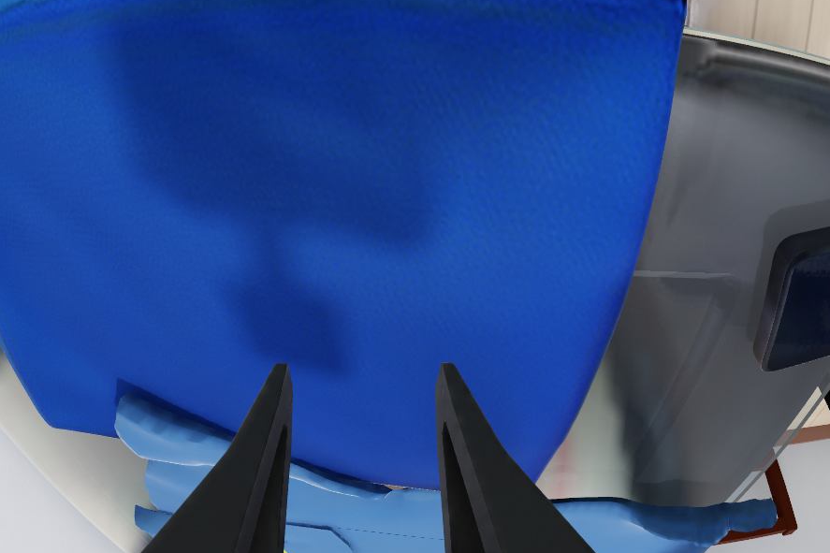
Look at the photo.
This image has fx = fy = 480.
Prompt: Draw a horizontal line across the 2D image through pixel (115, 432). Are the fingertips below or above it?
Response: The fingertips appear above pixel (115, 432) in the 2D image.

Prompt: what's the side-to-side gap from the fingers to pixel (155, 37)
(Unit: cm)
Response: It comes to 7.1 centimetres to the left.

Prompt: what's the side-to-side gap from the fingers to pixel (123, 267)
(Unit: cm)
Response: It comes to 11.6 centimetres to the left.

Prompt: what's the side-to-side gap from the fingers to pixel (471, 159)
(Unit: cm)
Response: It comes to 3.4 centimetres to the right.

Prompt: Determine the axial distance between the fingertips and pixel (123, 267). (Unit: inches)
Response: 3.3 inches more.

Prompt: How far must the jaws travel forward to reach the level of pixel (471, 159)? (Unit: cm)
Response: Around 6.0 centimetres forward.

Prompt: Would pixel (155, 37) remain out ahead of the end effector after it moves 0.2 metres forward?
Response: No.

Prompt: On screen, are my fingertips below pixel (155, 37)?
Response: Yes.

